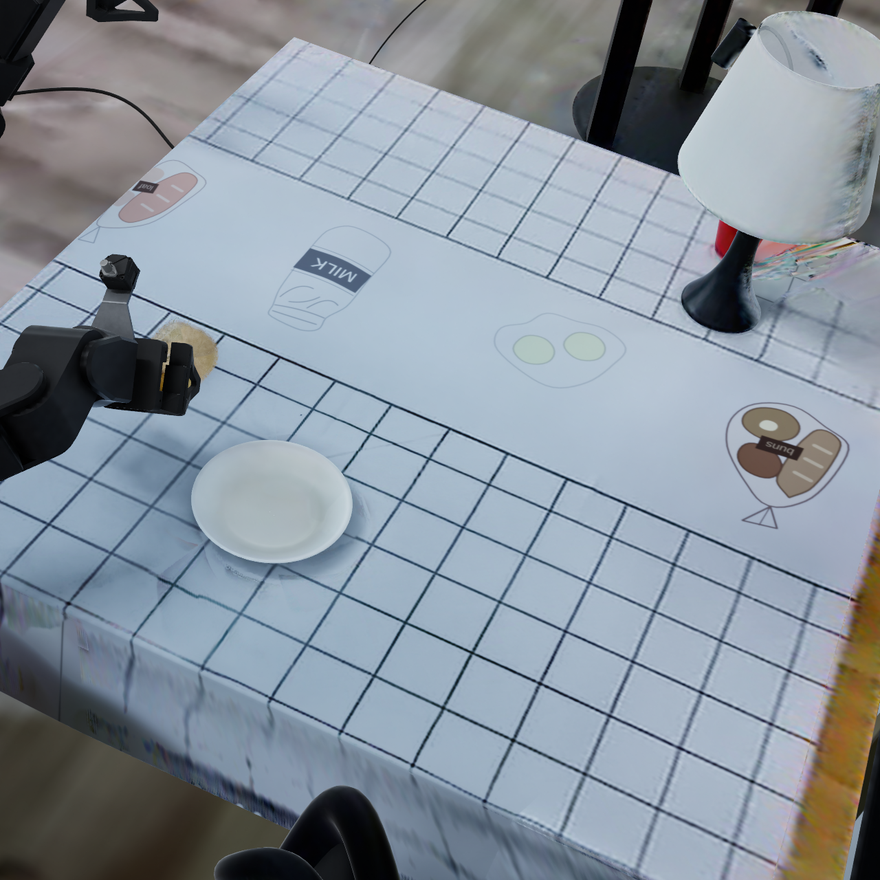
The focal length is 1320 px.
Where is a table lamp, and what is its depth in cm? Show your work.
Pixel: (774, 137)
Opposite edges: (679, 172), (876, 172)
Span in the image = 876 - 679 = 197 px
Physical span ≈ 20.9 cm
Depth = focal length × physical span / span in the image = 1320 × 20.9 / 197 = 140.0 cm
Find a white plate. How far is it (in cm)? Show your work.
Pixel: (284, 491)
Opposite edges: (191, 501), (352, 501)
Span in the image = 352 - 191 = 161 px
Physical span ≈ 15.7 cm
Depth = focal length × physical span / span in the image = 1320 × 15.7 / 161 = 128.7 cm
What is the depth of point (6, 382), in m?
1.072
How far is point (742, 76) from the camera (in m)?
1.388
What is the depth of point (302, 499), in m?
1.324
